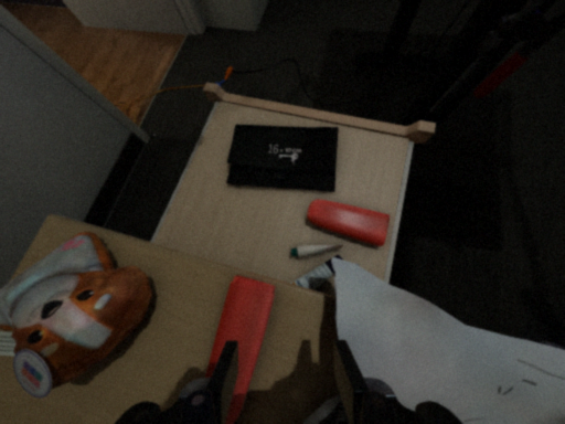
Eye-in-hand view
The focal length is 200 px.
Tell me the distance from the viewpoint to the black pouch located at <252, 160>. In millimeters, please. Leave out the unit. 317
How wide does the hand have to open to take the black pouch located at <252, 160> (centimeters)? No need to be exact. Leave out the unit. 10
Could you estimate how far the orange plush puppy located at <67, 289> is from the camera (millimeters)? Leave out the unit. 167
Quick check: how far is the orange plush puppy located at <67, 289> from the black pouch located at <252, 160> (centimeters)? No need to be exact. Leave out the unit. 25
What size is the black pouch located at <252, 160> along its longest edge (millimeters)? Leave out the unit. 165
